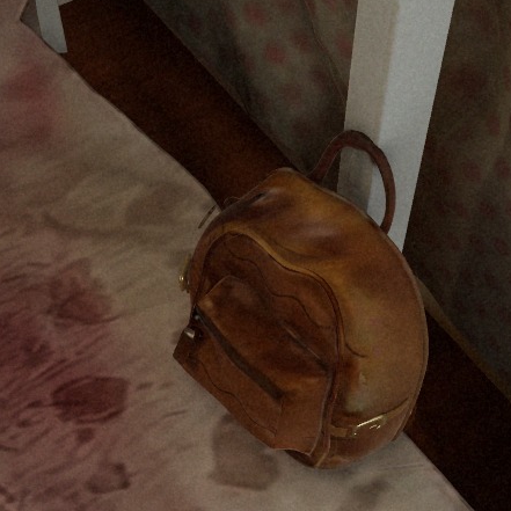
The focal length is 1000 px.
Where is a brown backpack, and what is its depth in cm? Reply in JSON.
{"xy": [333, 284], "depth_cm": 70.8}
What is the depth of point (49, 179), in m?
0.98
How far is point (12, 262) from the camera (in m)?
0.92
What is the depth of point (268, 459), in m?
0.83
